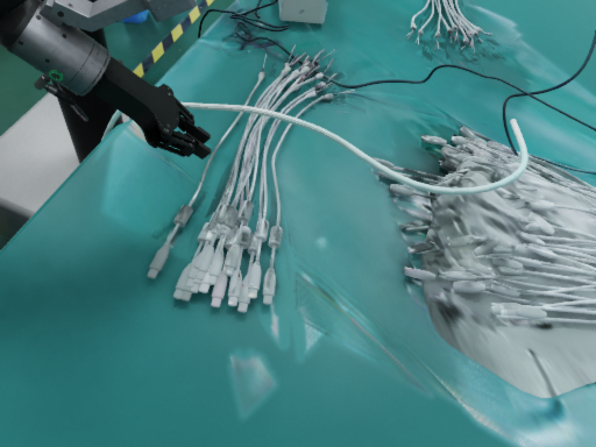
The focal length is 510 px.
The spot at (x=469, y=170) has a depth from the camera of 81.3 cm.
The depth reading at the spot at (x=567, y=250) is 73.6 cm.
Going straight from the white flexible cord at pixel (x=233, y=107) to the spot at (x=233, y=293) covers 28.7 cm.
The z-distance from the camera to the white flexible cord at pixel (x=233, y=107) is 76.2 cm.
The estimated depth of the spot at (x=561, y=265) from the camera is 72.8 cm.
